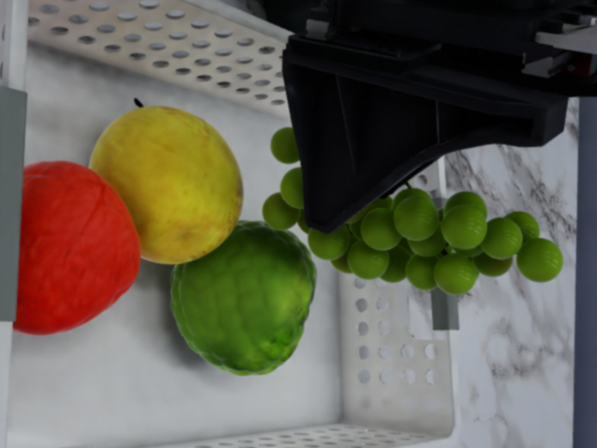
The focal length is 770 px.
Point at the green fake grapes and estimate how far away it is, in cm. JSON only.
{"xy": [405, 230], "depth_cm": 31.7}
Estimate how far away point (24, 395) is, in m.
0.337
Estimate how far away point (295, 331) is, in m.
0.371
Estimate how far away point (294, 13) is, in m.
0.483
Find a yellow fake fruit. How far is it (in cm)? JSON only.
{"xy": [200, 192], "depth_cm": 33.2}
